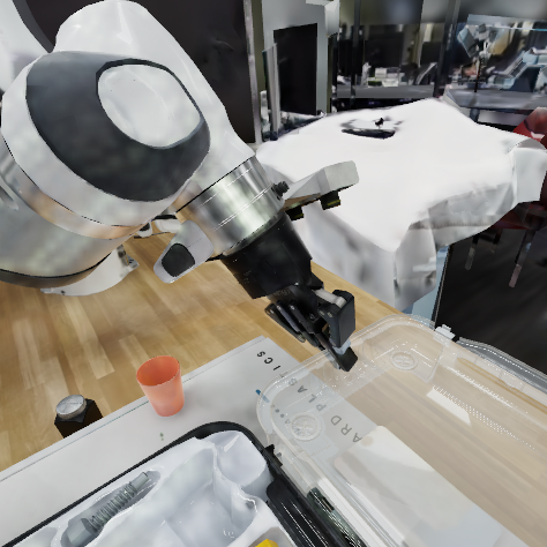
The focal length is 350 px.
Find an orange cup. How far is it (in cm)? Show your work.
Position in the image: (166, 372)
Opposite edges: (156, 356), (164, 416)
Span in the image = √((164 - 156)² + (416 - 356)²) = 61 px
Actual span ≈ 6.0 cm
Depth = focal length · actual span / span in the image = 350 · 6.0 / 61 = 34.4 cm
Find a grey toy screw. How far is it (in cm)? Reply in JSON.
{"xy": [83, 533], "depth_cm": 22.4}
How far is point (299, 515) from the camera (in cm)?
24.9
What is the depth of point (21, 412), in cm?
50.2
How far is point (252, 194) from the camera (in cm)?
28.0
